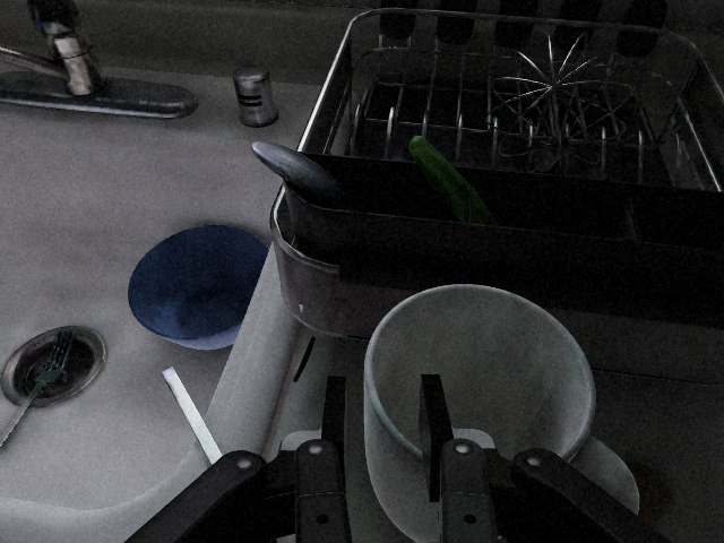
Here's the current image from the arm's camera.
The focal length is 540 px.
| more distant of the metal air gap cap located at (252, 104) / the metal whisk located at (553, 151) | The metal air gap cap |
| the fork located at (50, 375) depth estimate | 0.628m |
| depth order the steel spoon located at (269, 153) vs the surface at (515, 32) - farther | The surface at (515, 32) |
